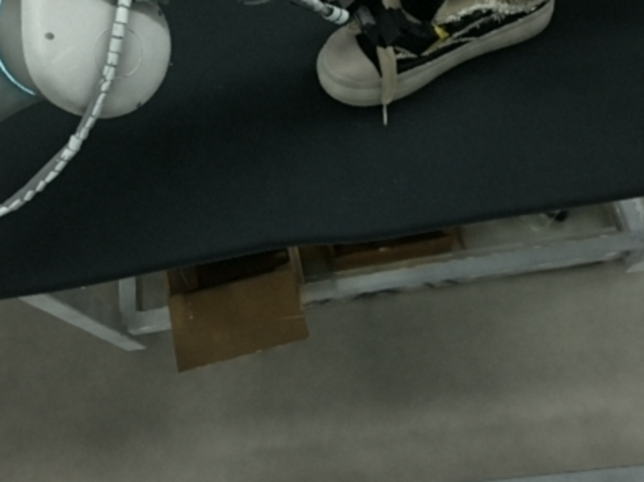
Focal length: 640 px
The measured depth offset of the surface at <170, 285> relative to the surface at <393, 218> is 54 cm.
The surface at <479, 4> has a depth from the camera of 58 cm.
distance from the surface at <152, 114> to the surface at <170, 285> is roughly 53 cm
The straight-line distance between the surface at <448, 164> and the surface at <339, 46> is 16 cm.
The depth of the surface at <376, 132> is 67 cm.
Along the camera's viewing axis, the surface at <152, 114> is 70 cm out.
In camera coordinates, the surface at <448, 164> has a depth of 65 cm.
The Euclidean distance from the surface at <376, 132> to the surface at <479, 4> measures 16 cm.
